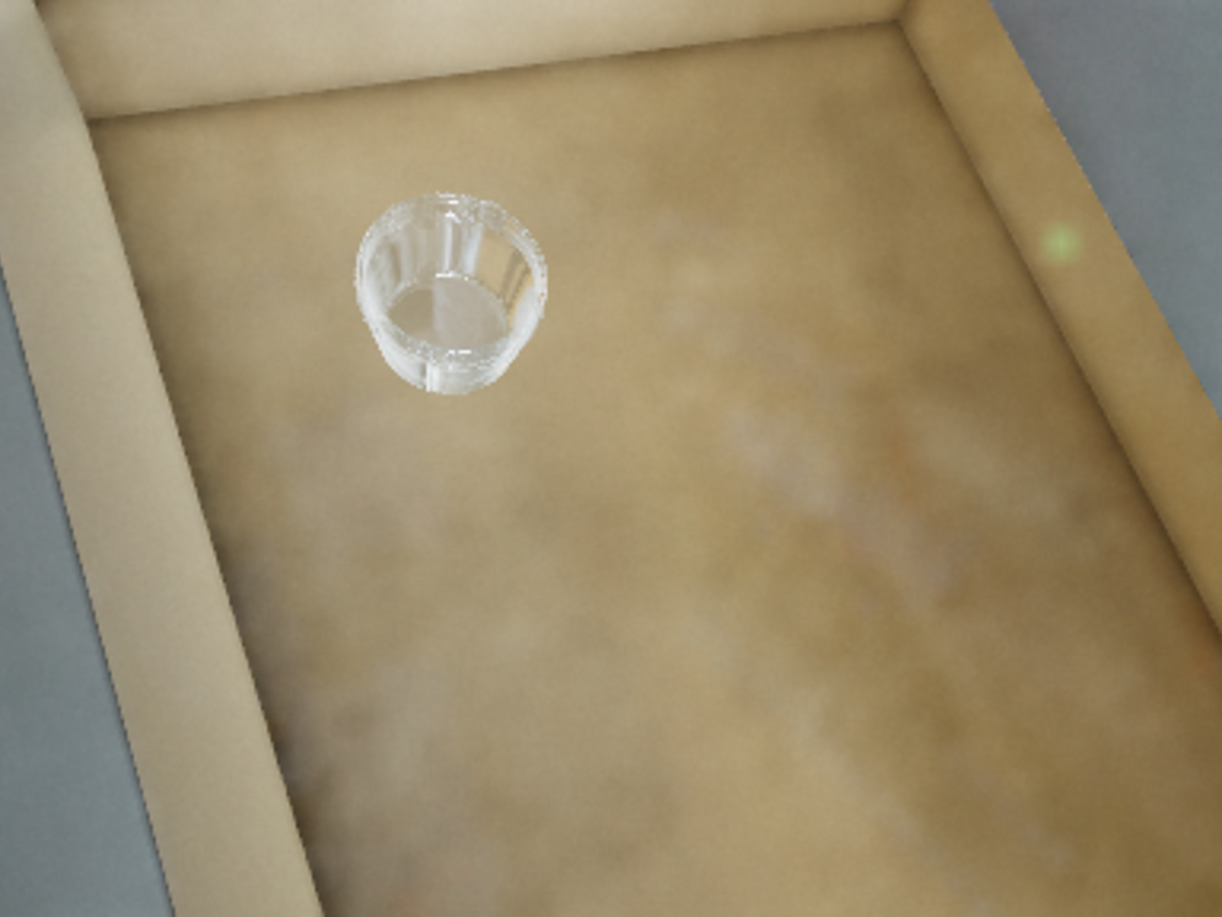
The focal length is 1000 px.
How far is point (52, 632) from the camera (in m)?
0.166
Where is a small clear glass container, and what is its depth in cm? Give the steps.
Position in the image: (466, 288)
Edge pixels: (451, 195), (451, 394)
Size in pixels = 394 - 195 = 199 px
Real size: about 9.3 cm
Depth = focal length * real size / size in pixels = 1000 * 9.3 / 199 = 46.7 cm
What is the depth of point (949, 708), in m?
0.518
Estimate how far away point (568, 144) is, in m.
0.567
